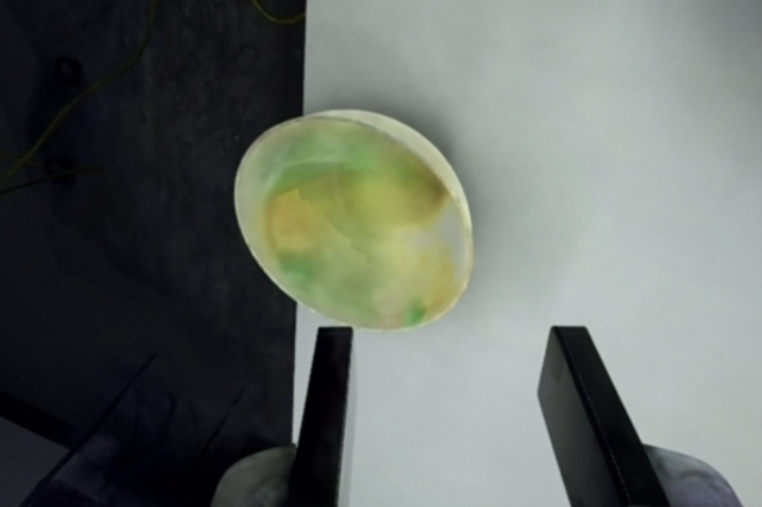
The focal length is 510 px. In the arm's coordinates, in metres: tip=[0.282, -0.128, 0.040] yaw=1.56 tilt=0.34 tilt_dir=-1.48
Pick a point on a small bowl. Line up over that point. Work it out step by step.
Small bowl: pixel (350, 217)
Spot straight below the gripper: (506, 174)
Error right in the image ≈ -0.057 m
Error up in the image ≈ -0.029 m
Image right, in the arm's axes = (cos(yaw), sin(yaw)) = (cos(1.56), sin(1.56)) = (0.011, 1.000)
Image up, in the arm's axes = (-sin(yaw), cos(yaw)) = (-1.000, 0.011)
Move = error right × image right + error up × image up = -0.057 × (0.011, 1.000) + (-0.029) × (-1.000, 0.011) = (0.028, -0.057) m
Target = tip + move = (0.282, -0.128) + (0.028, -0.057) = (0.310, -0.185) m
Distance to move = √(0.028² + (-0.057)²) = 0.064 m
Lined up to begin with (within 0.02 m)? 0.064 ≥ 0.02, so no
